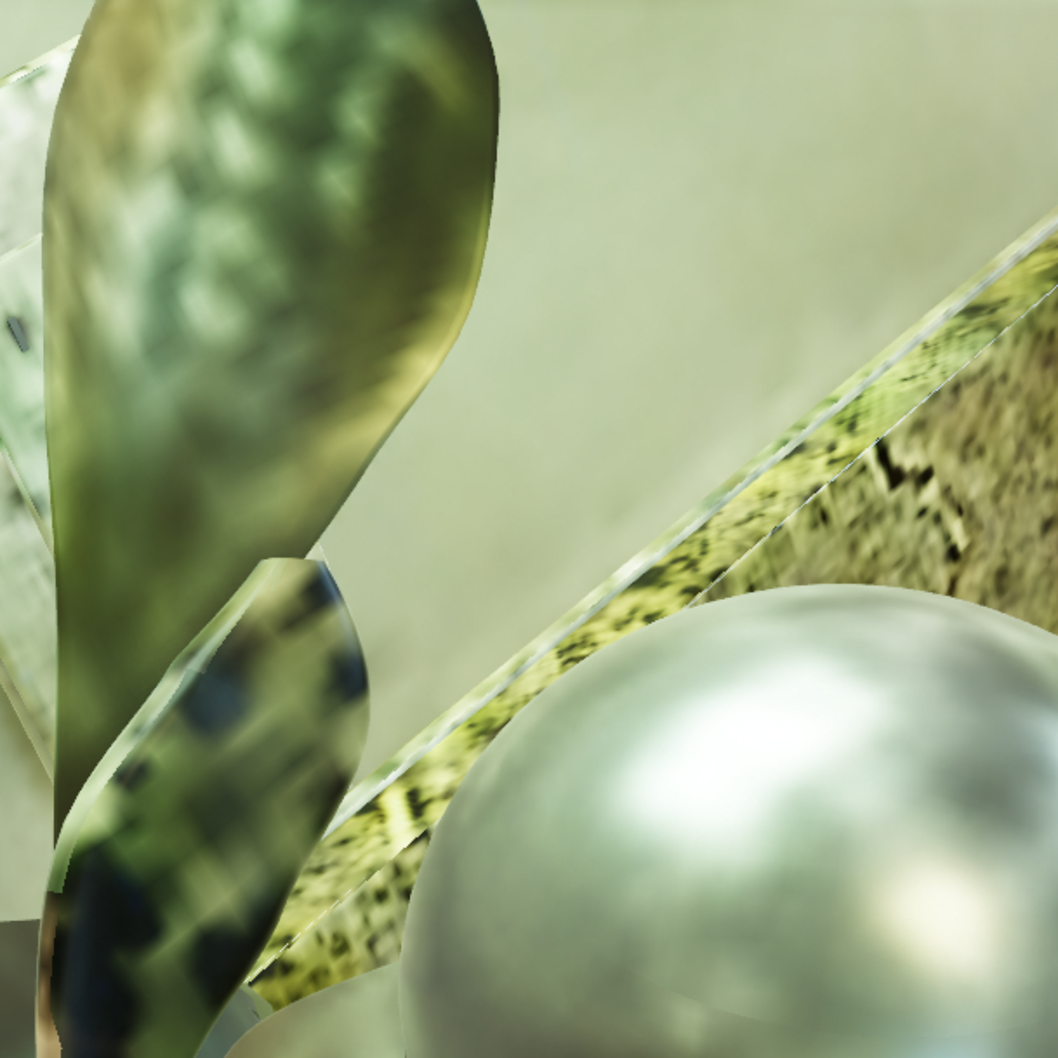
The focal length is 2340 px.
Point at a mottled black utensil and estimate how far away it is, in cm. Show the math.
Location: (228, 742)
Edges: (43, 901), (251, 970)
Span in the image = sqrt((251 - 43)^2 + (970 - 901)^2) = 219 px
True span: about 2.3 cm
Depth = focal length * true span / span in the image = 2340 * 2.3 / 219 = 24.6 cm
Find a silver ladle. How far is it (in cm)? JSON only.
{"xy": [1041, 923], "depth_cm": 19.3}
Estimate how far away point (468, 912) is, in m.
0.211
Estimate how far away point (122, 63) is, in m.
0.247
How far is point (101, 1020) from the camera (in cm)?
23.3
